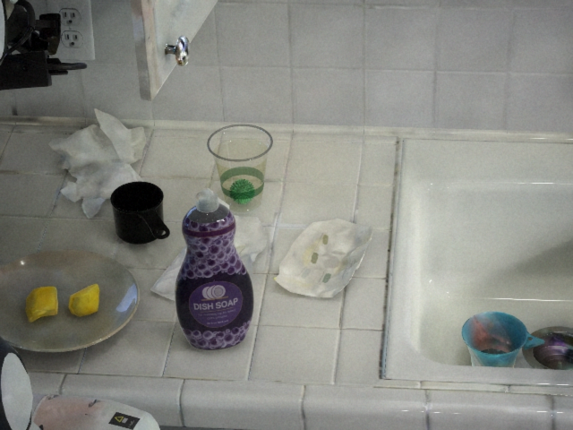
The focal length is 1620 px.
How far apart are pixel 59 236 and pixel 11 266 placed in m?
0.125

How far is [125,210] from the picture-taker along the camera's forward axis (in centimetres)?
235.3

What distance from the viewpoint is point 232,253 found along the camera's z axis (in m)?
2.050

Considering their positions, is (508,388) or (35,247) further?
(35,247)

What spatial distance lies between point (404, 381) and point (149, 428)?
50.6 centimetres

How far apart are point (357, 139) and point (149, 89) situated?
83.9 centimetres

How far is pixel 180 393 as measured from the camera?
2059 millimetres

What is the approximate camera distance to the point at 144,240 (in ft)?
7.580

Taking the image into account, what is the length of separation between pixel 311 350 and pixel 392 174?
0.420m

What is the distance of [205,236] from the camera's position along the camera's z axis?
2013 mm

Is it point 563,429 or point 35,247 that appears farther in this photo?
point 35,247

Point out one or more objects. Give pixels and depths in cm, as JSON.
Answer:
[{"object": "crumpled wrapper", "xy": [329, 260], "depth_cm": 227.4}, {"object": "clear plastic cup", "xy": [235, 150], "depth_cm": 237.6}, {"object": "white crumpled paper", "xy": [94, 168], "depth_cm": 245.3}, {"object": "purple bottle", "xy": [225, 298], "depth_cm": 207.8}, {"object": "black measuring cup", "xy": [127, 201], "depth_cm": 234.7}, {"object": "blue container", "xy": [491, 344], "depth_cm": 240.3}]

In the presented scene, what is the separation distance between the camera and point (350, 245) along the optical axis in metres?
2.301

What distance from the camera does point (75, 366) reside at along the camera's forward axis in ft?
6.922

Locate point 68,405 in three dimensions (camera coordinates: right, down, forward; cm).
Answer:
(-22.4, 19.5, 166.1)

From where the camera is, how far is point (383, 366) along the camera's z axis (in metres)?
2.092

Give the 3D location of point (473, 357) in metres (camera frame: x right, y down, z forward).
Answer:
(0.272, 0.208, 2.354)

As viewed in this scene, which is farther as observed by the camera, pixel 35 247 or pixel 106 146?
pixel 106 146
